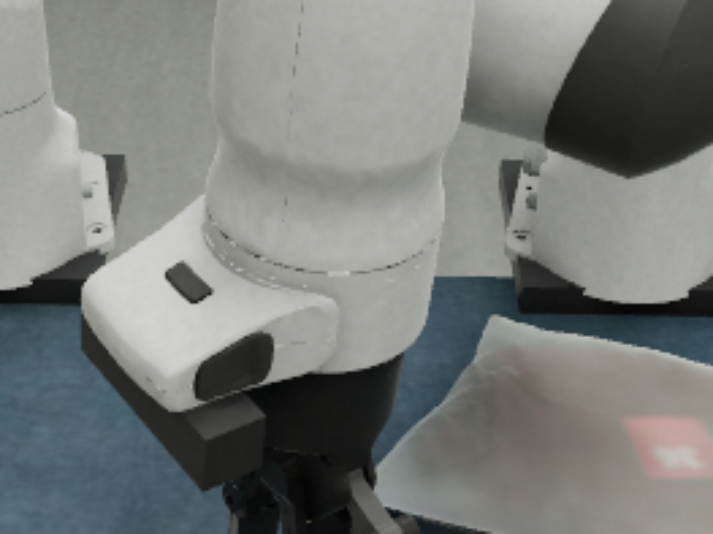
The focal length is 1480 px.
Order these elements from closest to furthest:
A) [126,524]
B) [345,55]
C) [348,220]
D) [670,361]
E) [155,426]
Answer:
[345,55], [348,220], [155,426], [126,524], [670,361]

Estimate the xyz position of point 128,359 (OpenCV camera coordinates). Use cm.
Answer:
(-7.9, 3.2, 51.0)

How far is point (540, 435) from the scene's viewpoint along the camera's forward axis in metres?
0.94

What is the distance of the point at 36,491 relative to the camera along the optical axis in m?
0.95

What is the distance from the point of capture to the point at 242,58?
47.6 cm

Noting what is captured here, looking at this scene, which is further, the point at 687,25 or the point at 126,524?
the point at 126,524

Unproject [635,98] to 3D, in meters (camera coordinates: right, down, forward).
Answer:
(0.096, -0.058, 0.517)

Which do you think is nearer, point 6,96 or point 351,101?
point 351,101

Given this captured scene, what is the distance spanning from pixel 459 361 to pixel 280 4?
0.66 meters

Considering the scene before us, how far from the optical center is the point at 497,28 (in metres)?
0.53

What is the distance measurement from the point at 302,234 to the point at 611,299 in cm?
65.6

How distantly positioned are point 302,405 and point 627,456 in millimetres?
421

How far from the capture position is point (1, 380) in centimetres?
105.5

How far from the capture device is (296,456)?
0.60m

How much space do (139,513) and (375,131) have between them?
526 mm

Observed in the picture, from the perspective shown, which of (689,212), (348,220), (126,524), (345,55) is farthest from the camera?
(689,212)

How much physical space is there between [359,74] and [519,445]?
1.683 ft

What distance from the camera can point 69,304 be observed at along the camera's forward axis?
3.734 ft

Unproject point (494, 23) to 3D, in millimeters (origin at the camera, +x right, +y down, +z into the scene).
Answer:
(49, -86, 528)

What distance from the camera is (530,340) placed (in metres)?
1.05

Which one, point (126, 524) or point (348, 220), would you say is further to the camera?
point (126, 524)

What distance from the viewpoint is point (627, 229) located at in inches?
43.41

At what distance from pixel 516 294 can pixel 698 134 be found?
632mm
